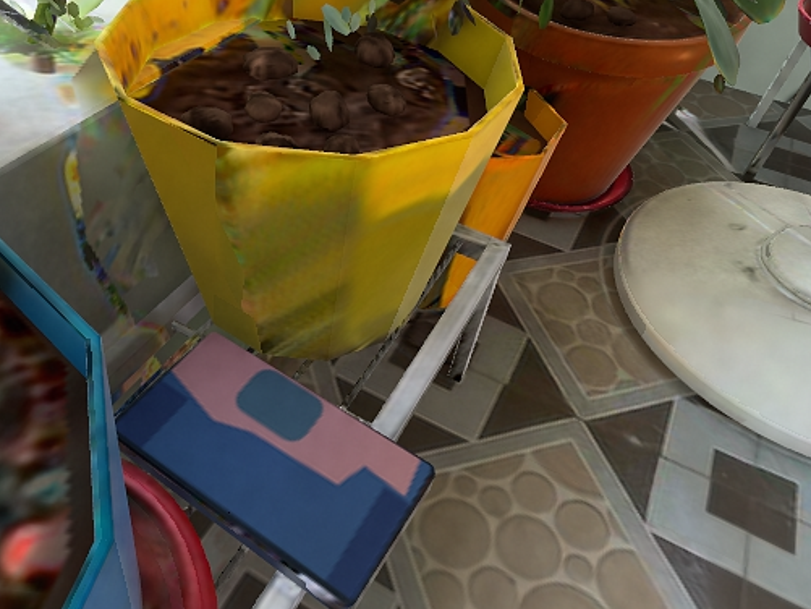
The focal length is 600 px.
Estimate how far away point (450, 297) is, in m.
0.612
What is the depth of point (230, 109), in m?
0.299
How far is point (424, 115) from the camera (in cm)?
30.9
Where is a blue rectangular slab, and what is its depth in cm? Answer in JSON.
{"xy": [275, 464], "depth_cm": 29.7}
